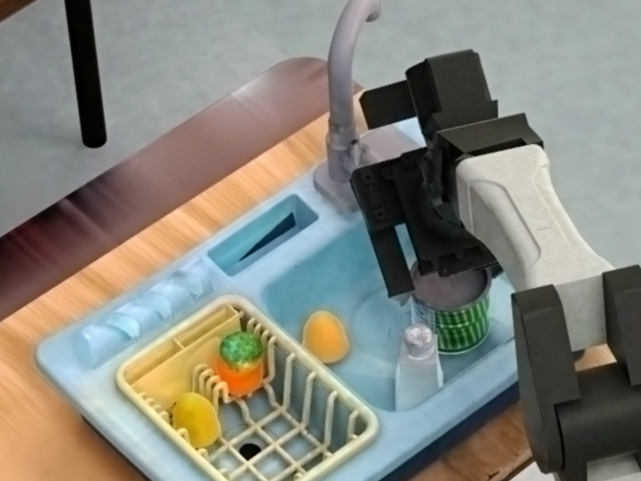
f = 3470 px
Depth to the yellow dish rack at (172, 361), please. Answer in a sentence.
Along the camera's viewing axis, the yellow dish rack at (172, 361) is 2.67 m out.
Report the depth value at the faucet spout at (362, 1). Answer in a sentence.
The distance from the camera to the faucet spout at (362, 1) is 2.70 m.
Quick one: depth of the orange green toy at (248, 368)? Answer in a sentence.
From the look of it, the orange green toy at (248, 368) is 2.67 m from the camera.
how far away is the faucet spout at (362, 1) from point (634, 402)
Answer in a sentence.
The Euclidean distance from point (634, 402) to the faucet spout at (362, 1) measures 0.53 m.
